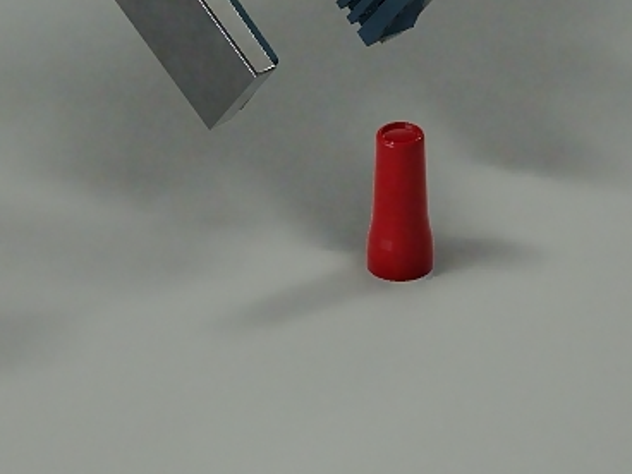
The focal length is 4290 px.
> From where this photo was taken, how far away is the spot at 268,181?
93.4 centimetres
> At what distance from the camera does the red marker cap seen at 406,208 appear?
89.0 centimetres
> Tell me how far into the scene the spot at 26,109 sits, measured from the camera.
96.3 centimetres
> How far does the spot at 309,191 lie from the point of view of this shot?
93.0 centimetres
